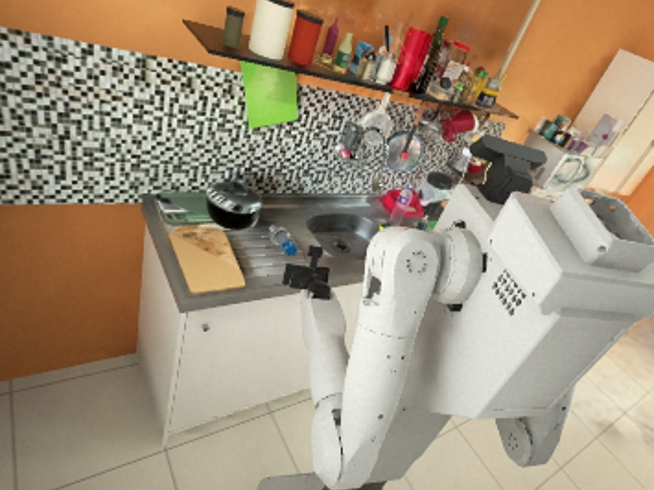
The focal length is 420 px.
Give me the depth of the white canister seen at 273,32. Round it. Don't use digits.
One hundred twenty-seven centimetres.
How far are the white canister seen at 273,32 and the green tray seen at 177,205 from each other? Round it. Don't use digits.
Seventy-three centimetres.
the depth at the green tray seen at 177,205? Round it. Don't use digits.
One hundred sixty-seven centimetres.
